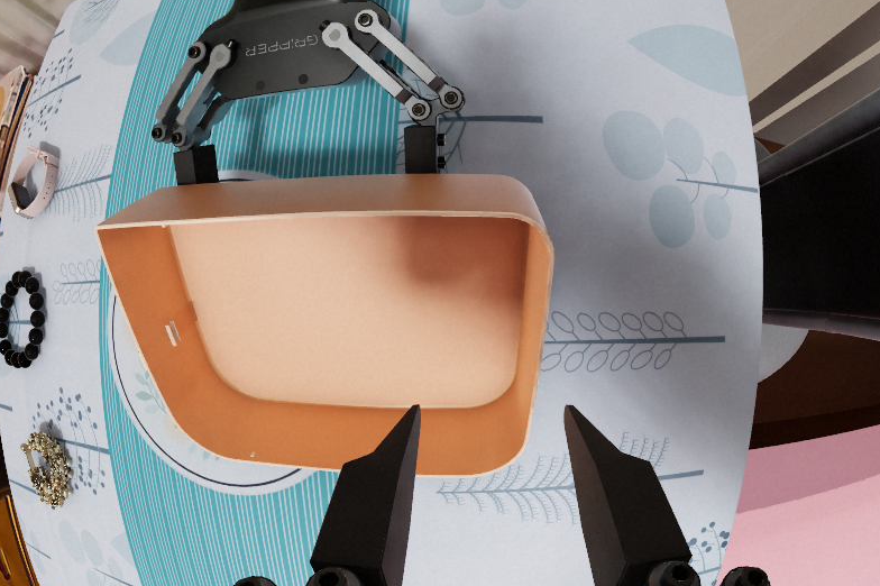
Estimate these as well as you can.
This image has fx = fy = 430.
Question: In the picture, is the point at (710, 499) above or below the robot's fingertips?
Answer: below

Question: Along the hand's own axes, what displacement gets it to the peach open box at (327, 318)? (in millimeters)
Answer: 77 millimeters left, 11 millimeters down, 84 millimeters forward

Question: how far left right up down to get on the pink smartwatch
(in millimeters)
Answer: 399 millimeters left, 73 millimeters up

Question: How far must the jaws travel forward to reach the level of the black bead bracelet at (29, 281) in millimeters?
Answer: about 113 millimeters

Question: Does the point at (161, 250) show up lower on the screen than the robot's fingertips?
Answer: no

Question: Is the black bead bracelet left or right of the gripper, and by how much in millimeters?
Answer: 379 millimeters left

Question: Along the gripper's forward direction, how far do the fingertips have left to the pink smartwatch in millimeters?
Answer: about 134 millimeters

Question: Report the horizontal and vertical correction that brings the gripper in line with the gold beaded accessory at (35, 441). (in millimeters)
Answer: 381 millimeters left, 117 millimeters down

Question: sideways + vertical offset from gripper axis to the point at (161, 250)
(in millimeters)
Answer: 156 millimeters left, 32 millimeters up

